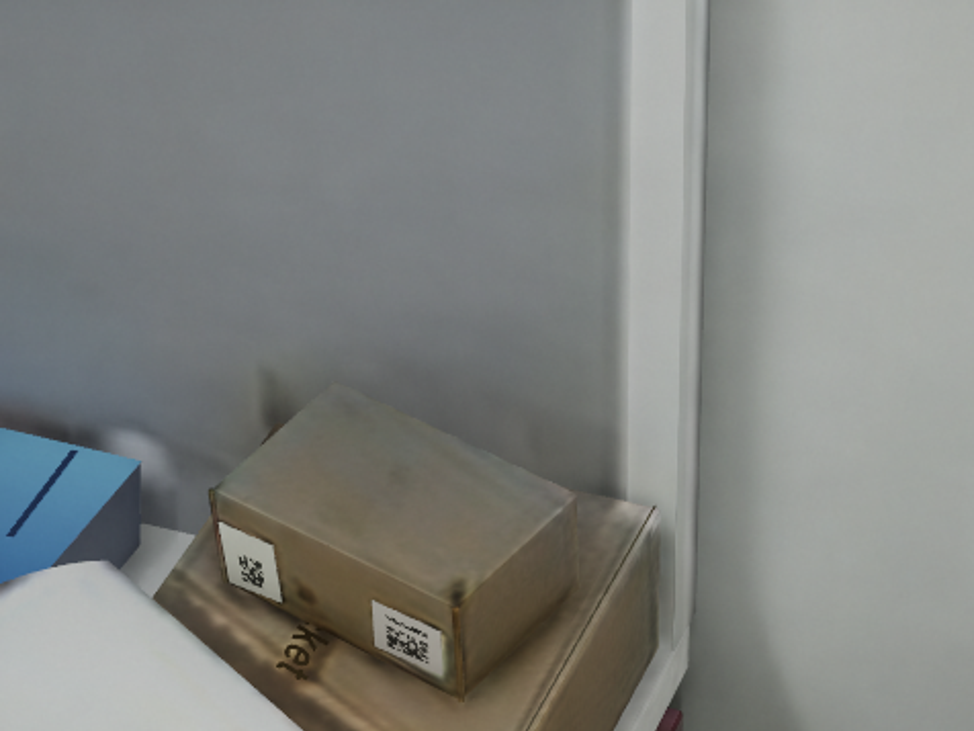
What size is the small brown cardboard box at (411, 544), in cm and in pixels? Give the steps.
Physical size ≈ 14.2 cm
Edges: (245, 460), (550, 614)
Size in the image = sqrt((550 - 245)^2 + (614 - 460)^2) = 342 px
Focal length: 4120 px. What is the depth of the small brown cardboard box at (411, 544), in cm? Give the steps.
Distance from the camera = focal length * physical size / size in the image = 4120 * 14.2 / 342 = 171.1 cm
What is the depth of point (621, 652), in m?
1.762
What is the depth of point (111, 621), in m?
1.689
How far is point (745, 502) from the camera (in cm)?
182.1
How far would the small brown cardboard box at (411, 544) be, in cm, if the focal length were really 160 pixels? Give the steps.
Distance from the camera = focal length * physical size / size in the image = 160 * 14.2 / 342 = 6.6 cm
